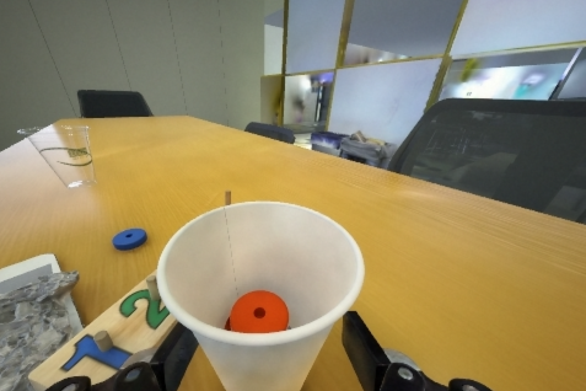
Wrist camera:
the blue disc near (134, 240) separation from fingertips:
211 millimetres
side offset from the jaws to point (138, 301):
Left 104 millimetres
point (238, 214) fingertip range:
66 millimetres
depth of point (138, 301):
162 millimetres
